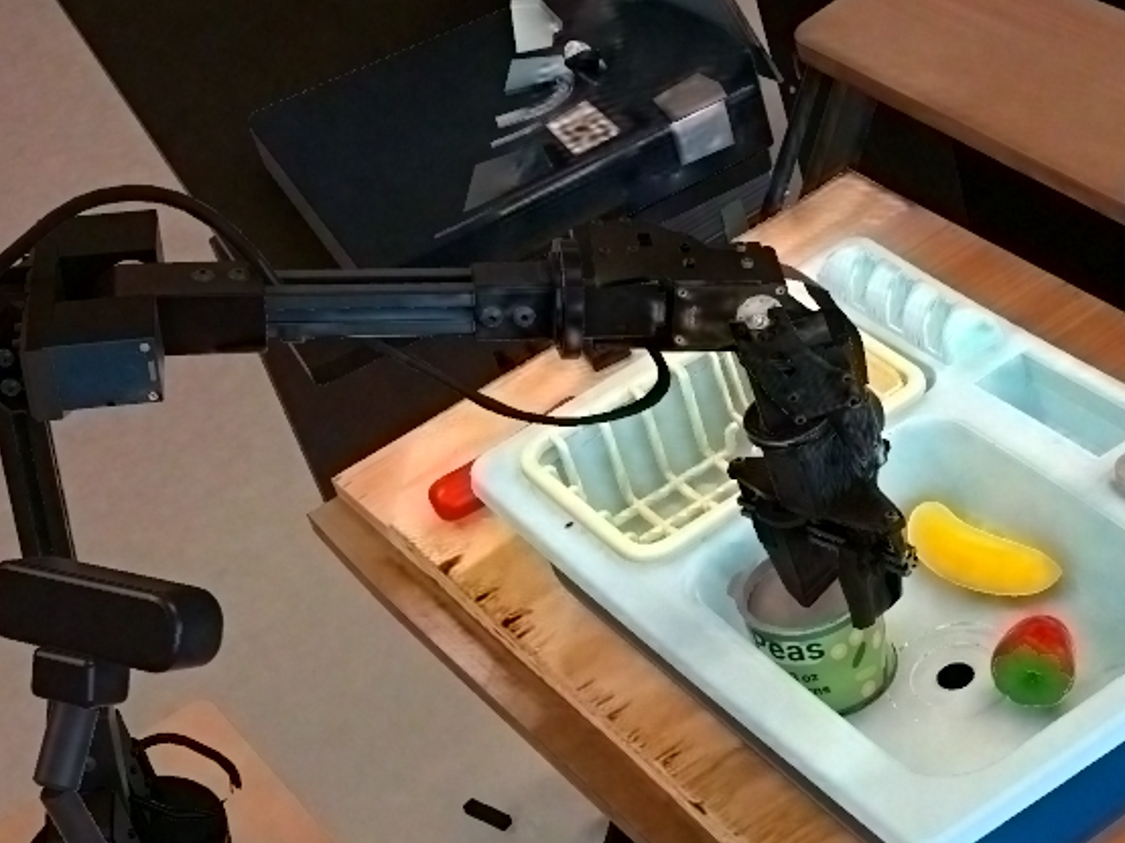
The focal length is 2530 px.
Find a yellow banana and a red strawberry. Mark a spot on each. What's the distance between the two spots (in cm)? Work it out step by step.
Yellow banana: at (977, 557), depth ≈ 120.0 cm
Red strawberry: at (1050, 646), depth ≈ 112.5 cm
Gap in the image plane ≈ 4.6 cm
Depth gap = 120.0 - 112.5 = 7.5 cm
Total distance = sqrt(gap in the image plane^2 + depth gap^2) = sqrt(4.6^2 + 7.5^2) = 8.8 cm
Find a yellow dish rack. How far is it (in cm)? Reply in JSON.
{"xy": [671, 545], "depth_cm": 120.2}
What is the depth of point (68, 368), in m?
0.953
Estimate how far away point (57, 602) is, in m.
0.868
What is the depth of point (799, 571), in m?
1.137
